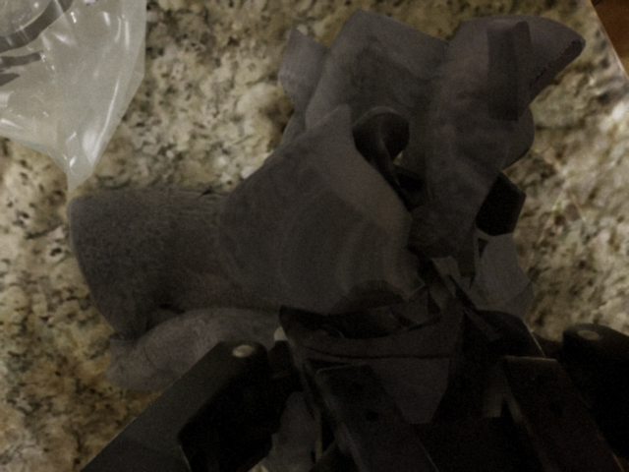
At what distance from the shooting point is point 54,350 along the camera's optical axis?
0.295 meters

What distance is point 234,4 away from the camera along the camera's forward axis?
0.244 m

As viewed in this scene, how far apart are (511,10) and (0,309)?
0.322 meters

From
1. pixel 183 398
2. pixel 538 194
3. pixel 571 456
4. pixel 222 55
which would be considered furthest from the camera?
pixel 538 194

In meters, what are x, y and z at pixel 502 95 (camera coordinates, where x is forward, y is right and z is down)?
(0.100, 0.038, -0.028)

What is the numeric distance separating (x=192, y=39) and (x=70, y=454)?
0.869ft

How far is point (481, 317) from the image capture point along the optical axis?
0.392ft

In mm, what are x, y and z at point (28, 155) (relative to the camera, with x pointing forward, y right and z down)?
(261, -149, -42)

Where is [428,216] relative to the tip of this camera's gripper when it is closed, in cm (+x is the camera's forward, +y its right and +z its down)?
(-5.2, 0.5, -2.7)

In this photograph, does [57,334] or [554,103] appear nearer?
[554,103]

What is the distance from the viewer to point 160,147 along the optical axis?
0.263 metres

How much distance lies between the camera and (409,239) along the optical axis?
122 mm

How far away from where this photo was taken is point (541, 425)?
83mm

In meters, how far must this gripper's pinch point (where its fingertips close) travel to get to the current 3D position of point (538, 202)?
0.159

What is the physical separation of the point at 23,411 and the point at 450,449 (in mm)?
307

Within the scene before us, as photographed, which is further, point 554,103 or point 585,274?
point 585,274

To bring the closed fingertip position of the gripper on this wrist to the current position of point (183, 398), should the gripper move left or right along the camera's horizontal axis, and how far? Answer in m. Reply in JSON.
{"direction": "left", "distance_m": 0.048}

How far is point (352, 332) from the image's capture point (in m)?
0.144

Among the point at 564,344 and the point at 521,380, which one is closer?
the point at 521,380

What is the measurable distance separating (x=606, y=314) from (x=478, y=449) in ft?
0.881

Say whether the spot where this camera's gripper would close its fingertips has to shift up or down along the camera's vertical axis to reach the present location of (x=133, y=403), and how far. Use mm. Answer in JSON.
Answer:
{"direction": "down", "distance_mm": 81}

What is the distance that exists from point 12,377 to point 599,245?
0.358 m

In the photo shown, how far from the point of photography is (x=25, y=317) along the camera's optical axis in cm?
28.8

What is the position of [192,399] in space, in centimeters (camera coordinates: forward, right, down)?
(9.8, -2.4, 3.2)

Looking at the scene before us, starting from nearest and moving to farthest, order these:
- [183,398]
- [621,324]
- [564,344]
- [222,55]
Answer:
[183,398] → [564,344] → [222,55] → [621,324]

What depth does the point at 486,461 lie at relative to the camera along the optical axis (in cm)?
8.4

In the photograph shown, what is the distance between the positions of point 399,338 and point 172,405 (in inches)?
2.00
